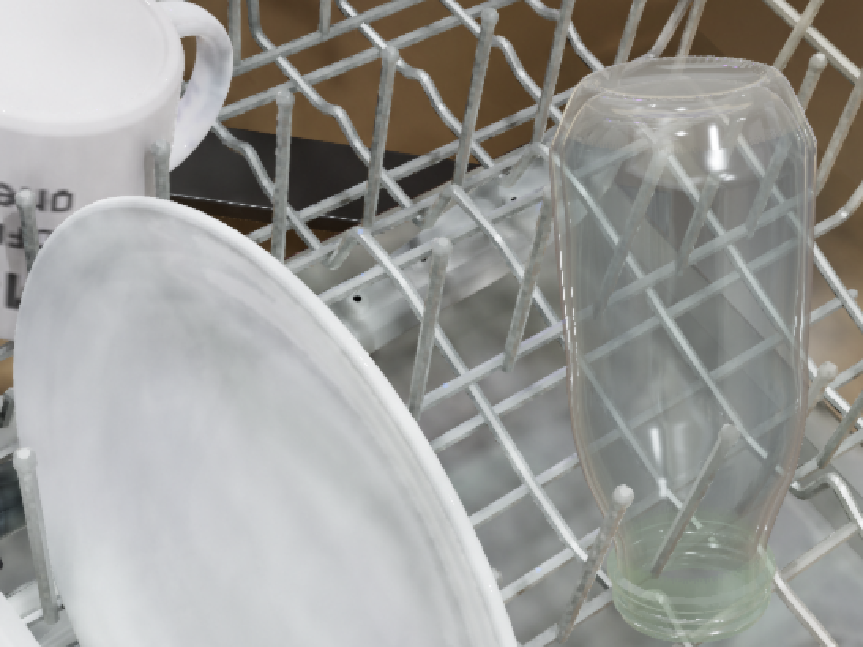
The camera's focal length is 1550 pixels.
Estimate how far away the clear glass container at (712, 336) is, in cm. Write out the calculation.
True size: about 17.3 cm
Opposite edges: (683, 57), (683, 641)
Size in the image = 641 - 57 = 584 px
Depth = focal length * true size / size in the image = 1550 * 17.3 / 584 = 45.9 cm
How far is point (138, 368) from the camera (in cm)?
38.9
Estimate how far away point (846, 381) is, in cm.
58.2
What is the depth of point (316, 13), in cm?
146.9
